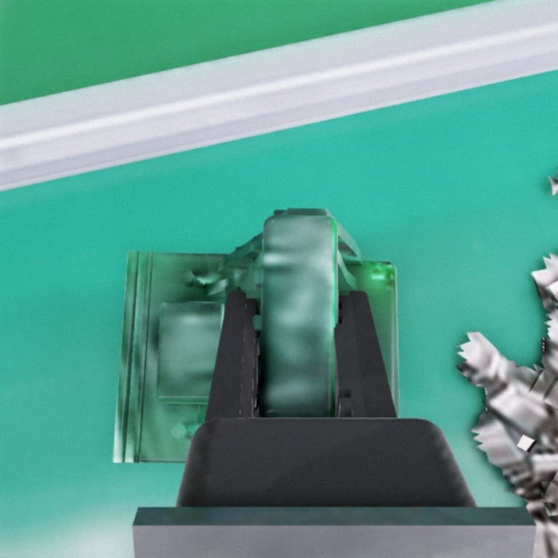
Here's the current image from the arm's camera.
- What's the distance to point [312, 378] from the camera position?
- 12.4 centimeters
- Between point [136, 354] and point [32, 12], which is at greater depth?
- point [32, 12]
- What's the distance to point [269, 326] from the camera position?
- 12.6 centimeters
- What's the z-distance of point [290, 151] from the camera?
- 24.6 centimeters
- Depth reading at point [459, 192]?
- 24.2 centimeters
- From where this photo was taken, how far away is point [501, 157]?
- 24.5 centimeters
